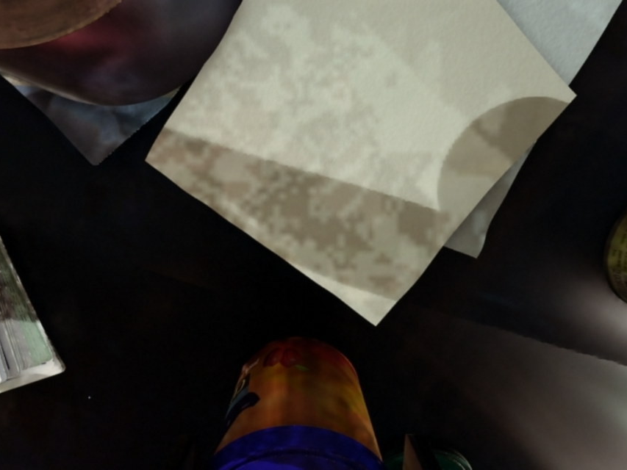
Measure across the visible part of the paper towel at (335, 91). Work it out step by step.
Real size ≈ 15.9 cm
Edges: (232, 19), (483, 196)
Apparent size = sqrt((483 - 232)^2 + (196 - 19)^2) = 307 px
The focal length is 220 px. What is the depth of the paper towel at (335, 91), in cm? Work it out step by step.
Depth = focal length * real size / apparent size = 220 * 15.9 / 307 = 11.4 cm
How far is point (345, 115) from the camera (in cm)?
11.5
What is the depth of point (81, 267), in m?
0.136
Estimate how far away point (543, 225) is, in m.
0.131
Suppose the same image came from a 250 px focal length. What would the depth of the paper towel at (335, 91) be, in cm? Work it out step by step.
Depth = focal length * real size / apparent size = 250 * 15.9 / 307 = 12.9 cm
